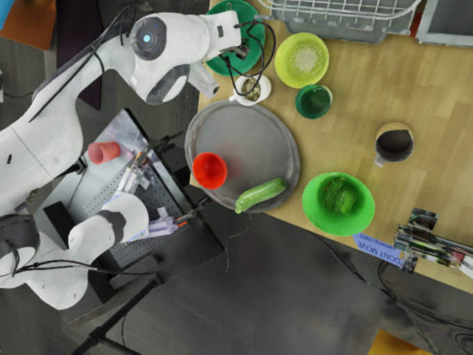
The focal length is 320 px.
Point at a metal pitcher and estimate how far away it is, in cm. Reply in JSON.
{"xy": [401, 146], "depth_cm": 70.5}
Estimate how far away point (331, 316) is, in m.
1.757
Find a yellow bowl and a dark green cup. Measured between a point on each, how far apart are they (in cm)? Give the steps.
Yellow bowl: at (286, 77), depth ≈ 76.7 cm
Dark green cup: at (316, 103), depth ≈ 77.2 cm
Gap across the image ≈ 9.5 cm
Depth gap = 77.2 − 76.7 = 0.5 cm
Total distance = √(gap across the image² + depth gap²) = √(9.5² + 0.5²) = 9.5 cm
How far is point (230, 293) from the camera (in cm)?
207.9
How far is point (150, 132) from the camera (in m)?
2.062
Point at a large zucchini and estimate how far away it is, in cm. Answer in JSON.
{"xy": [276, 186], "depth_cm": 83.9}
